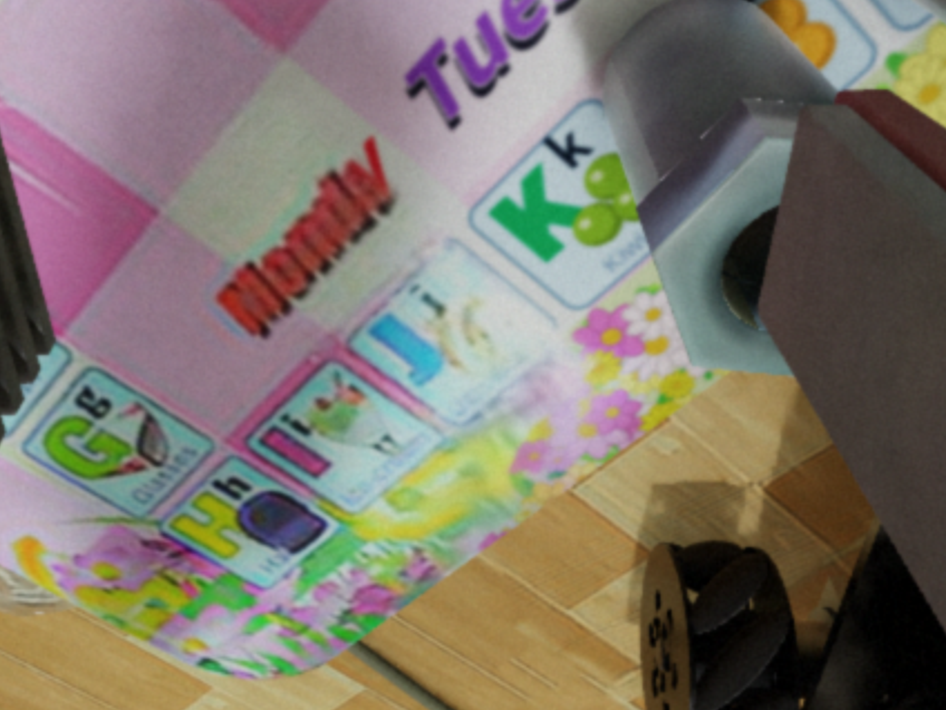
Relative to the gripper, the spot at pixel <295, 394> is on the left.
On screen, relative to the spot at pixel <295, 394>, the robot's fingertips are higher.
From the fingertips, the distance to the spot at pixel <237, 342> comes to 135mm.
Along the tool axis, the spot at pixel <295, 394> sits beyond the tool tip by 103mm.
